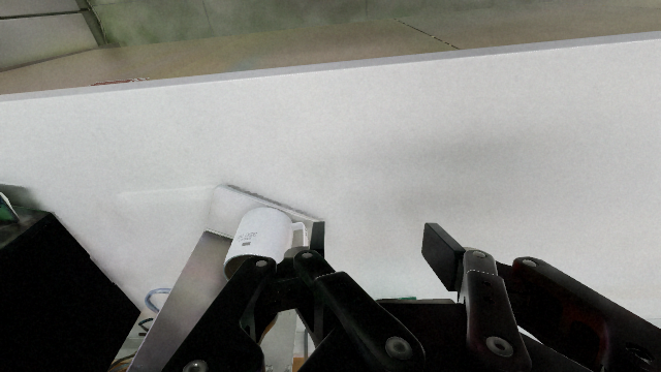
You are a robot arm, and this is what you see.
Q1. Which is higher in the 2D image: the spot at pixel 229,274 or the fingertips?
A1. The fingertips are higher in the 2D image.

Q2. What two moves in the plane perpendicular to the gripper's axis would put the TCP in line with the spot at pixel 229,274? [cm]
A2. Jog 15.7 cm left and 14.9 cm down.

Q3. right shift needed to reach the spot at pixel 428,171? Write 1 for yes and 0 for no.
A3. 1

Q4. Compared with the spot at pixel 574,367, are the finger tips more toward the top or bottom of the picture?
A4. The finger tips are closer to the top edge than the spot at pixel 574,367.

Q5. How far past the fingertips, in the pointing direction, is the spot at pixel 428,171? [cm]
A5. Something like 23.8 cm.

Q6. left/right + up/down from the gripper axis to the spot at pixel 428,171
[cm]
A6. Move 12.7 cm right and 1.9 cm down.

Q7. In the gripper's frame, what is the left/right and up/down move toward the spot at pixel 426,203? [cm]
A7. Go 13.7 cm right and 7.6 cm down.

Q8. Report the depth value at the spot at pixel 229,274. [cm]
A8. The spot at pixel 229,274 sits about 38.0 cm away.

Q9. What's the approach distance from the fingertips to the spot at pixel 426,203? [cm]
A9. About 25.7 cm.

